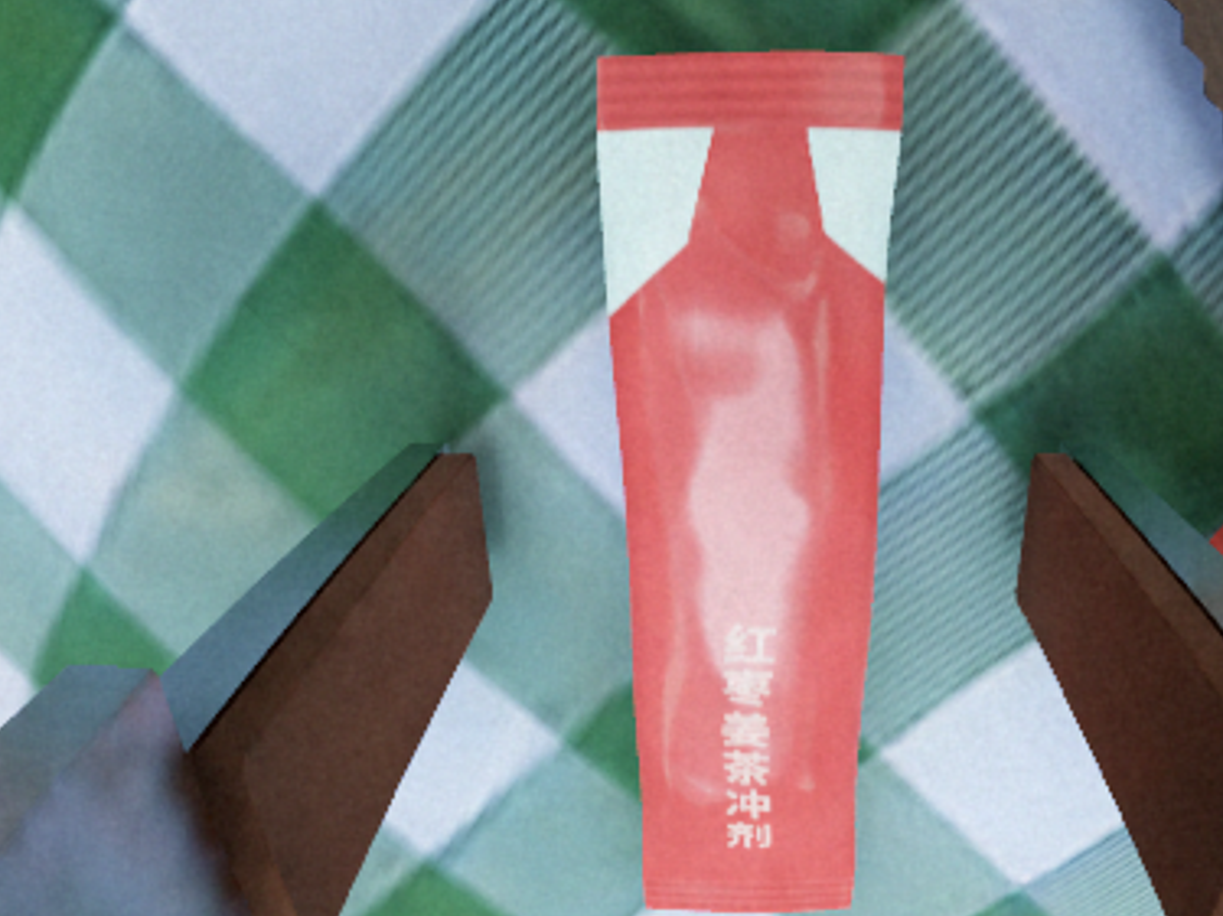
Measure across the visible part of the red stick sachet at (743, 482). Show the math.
True size ≈ 2.3 cm
Edges: (622, 482), (876, 482)
Size in the image = 876 - 622 = 254 px
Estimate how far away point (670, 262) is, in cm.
7.5
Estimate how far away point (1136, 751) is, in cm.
5.6
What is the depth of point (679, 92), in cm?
7.1
